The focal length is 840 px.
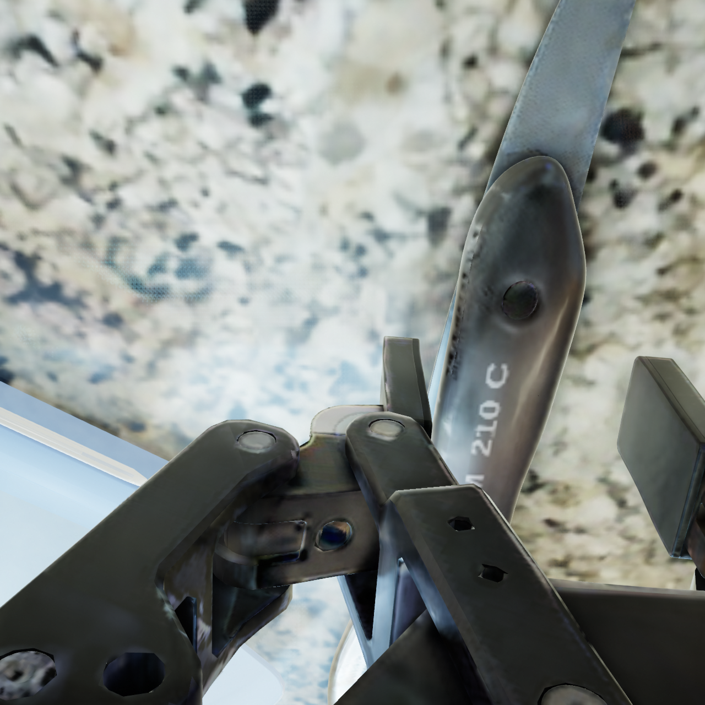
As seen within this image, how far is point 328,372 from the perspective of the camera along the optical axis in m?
0.183

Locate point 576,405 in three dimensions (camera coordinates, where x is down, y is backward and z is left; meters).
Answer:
(0.012, -0.186, -0.050)

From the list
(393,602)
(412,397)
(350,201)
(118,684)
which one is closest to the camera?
(118,684)

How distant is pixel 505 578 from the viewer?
85 millimetres

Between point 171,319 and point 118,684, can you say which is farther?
point 171,319

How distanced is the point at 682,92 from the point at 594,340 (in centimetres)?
5.3

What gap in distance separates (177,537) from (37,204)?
9.2 centimetres

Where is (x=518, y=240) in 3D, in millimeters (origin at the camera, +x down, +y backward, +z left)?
(-20, -146, -29)

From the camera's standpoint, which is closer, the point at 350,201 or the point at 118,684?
the point at 118,684

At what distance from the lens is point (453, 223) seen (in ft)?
0.524

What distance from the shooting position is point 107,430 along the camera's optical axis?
0.197m

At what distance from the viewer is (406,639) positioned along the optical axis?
87 millimetres

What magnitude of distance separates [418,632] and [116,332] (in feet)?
0.369

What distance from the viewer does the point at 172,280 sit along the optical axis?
170 millimetres

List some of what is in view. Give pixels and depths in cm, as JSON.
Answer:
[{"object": "dark-handled kitchen utensil", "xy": [505, 325], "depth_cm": 15.3}]

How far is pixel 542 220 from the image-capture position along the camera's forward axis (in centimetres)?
14.4

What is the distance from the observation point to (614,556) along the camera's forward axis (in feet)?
0.709

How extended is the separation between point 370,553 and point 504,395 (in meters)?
0.052
